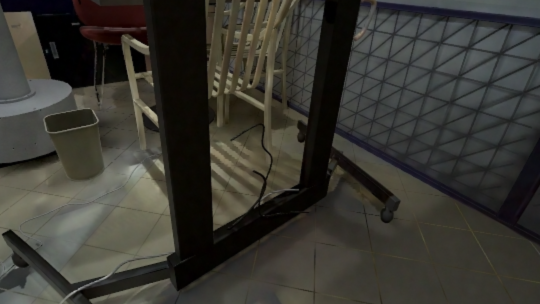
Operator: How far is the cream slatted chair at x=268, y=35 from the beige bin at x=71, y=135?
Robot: 90 cm.
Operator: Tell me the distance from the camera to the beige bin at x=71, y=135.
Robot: 122 cm.
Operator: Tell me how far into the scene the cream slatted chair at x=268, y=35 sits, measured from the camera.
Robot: 120 cm.
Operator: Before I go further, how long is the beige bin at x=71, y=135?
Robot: 32 cm.
